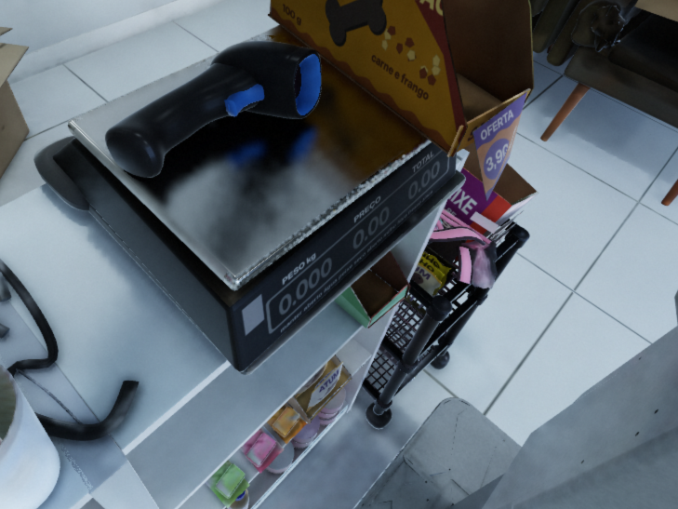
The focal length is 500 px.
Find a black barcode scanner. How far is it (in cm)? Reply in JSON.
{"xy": [234, 86], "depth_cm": 40.9}
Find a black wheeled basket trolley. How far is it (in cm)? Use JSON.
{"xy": [400, 377], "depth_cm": 106.2}
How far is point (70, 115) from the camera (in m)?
1.921
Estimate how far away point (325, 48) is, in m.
0.510
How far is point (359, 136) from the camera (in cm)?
44.6
